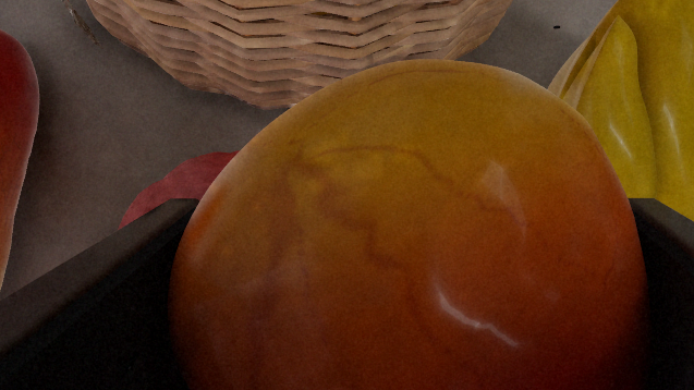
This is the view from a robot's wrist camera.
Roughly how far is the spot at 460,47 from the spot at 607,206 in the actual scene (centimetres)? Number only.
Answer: 13.4
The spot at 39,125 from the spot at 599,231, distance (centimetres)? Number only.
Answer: 20.5
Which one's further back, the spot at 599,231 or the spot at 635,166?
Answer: spot at 635,166
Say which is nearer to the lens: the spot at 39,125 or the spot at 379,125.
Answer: spot at 379,125
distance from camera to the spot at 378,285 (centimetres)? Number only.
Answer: 4.4
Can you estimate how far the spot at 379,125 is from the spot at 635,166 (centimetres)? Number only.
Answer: 11.6
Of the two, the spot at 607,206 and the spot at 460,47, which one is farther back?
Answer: spot at 460,47
